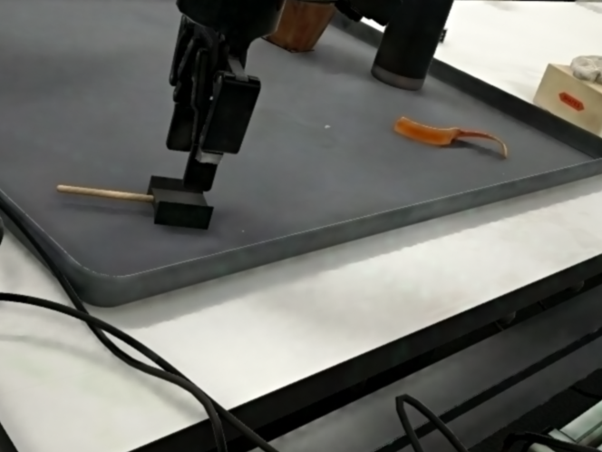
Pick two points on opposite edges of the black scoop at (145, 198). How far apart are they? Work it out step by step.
Actual span ≈ 12.0 cm
Endpoints: (57, 187), (213, 207)
Span in the image = √((213 − 57)² + (207 − 187)²) = 157 px
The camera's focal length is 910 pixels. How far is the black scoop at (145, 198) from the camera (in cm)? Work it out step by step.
Depth = focal length × actual span ÷ span in the image = 910 × 12.0 ÷ 157 = 69.6 cm
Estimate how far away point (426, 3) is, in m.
1.13
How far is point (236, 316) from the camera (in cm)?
61.6
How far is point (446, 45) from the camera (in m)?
1.52
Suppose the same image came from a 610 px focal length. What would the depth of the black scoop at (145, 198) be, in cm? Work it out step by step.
Depth = focal length × actual span ÷ span in the image = 610 × 12.0 ÷ 157 = 46.6 cm
